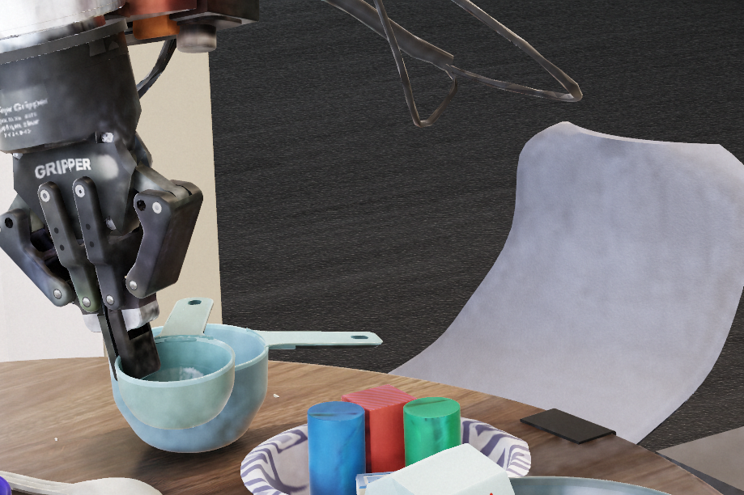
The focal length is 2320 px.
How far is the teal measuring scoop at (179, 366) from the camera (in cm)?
122.8
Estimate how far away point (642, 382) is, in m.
2.917
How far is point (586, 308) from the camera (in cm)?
298.5
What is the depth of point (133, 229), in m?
1.161
